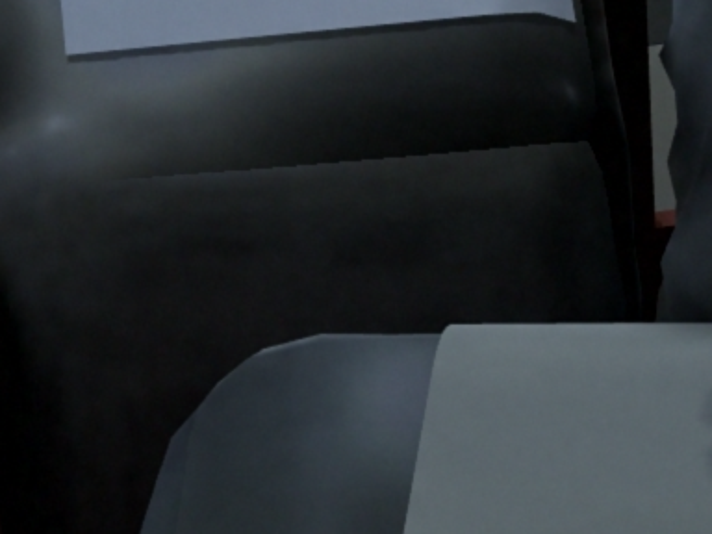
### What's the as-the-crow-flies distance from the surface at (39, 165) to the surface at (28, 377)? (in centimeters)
2.3 centimeters

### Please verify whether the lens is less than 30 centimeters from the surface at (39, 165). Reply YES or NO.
NO

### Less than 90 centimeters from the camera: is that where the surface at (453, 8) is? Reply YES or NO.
YES

